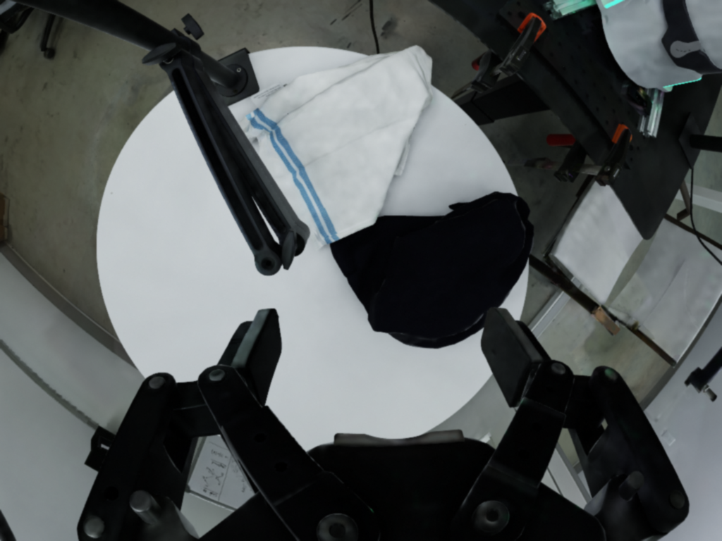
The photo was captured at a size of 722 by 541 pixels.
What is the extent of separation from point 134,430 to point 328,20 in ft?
4.320

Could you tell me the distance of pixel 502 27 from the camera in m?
0.307

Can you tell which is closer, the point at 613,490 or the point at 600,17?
the point at 613,490

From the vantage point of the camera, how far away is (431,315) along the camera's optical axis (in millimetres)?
496

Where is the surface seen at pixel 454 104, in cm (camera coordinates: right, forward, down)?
(15.1, 46.4, -26.9)

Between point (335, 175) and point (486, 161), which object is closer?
point (335, 175)

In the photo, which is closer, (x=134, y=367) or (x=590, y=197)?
(x=590, y=197)

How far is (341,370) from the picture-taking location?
630mm

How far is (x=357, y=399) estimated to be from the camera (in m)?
0.660

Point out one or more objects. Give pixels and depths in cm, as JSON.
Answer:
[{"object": "white towel", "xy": [339, 139], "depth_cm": 44.2}, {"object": "white chair", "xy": [608, 232], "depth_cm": 87.0}, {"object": "black garment", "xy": [434, 303], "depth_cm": 48.8}]

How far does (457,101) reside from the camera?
80.4 cm

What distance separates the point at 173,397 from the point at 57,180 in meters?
1.845

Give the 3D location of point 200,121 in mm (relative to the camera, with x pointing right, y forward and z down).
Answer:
(-152, 259, -141)

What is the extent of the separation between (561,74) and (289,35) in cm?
104.4

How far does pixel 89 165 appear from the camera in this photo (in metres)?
1.075

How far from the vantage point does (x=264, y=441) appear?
0.194ft

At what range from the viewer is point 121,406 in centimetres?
113.3

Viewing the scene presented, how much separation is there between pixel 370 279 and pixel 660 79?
55.9cm
